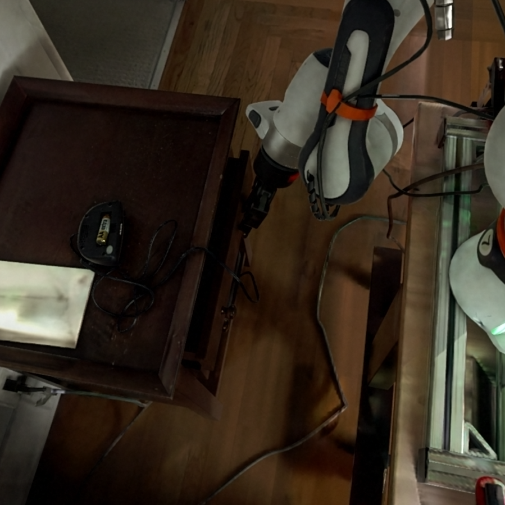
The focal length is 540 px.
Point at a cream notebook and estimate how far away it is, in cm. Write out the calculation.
Pixel: (55, 304)
Edge pixels: (24, 342), (33, 264)
Span in pixels = sqrt((33 - 24)^2 + (342 - 264)^2) = 79 px
True span ≈ 12.2 cm
Depth = focal length * true span / span in pixels = 540 * 12.2 / 79 = 83.4 cm
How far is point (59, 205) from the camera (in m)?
0.904
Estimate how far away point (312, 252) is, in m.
1.546
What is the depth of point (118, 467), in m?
1.342
